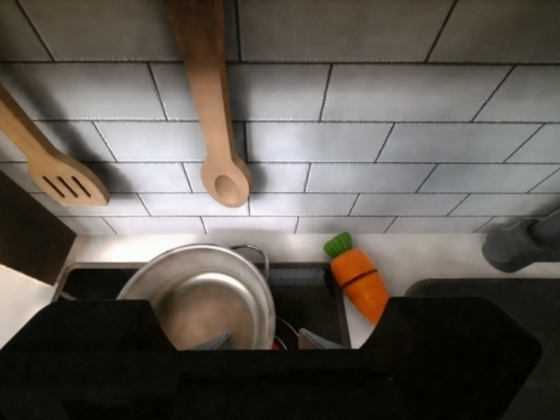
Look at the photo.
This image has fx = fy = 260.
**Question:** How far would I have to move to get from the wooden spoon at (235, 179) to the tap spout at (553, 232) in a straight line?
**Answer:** 10.5 inches

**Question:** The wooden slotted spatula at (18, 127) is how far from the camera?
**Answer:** 5.4 inches

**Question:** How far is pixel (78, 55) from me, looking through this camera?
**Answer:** 5.1 inches

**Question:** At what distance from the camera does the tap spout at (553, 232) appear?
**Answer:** 9.3 inches

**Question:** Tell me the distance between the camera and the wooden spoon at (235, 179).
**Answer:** 7.0 inches

